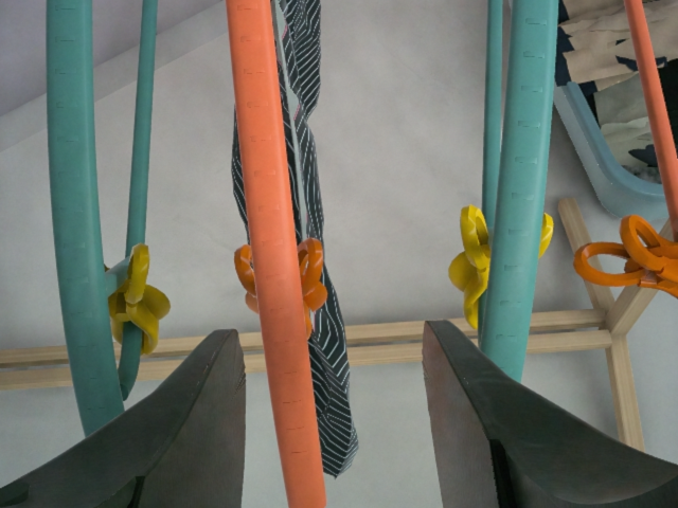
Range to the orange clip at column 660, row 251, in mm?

Roughly 209 mm.

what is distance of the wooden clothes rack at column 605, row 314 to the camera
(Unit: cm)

Roughly 61.4 cm.

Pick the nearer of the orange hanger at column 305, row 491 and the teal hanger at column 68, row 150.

The teal hanger.

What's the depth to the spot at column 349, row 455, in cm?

Roughly 32.8 cm.

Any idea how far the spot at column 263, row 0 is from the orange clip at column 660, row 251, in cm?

Roughly 11.9 cm.

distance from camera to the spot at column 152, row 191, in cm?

Roughly 73.7 cm.

